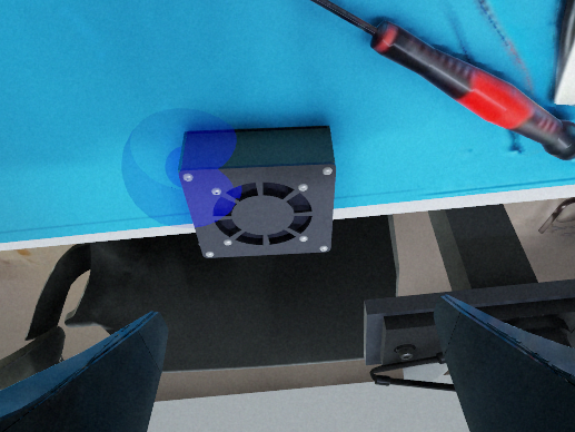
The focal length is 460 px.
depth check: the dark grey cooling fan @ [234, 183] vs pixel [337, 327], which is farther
pixel [337, 327]
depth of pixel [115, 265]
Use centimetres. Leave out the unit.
88.4
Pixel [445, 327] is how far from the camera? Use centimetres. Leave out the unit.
13.8
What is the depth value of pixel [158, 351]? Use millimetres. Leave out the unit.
142
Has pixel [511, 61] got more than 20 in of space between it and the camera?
nope
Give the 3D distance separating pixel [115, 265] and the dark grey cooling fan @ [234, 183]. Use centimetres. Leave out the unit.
76.7
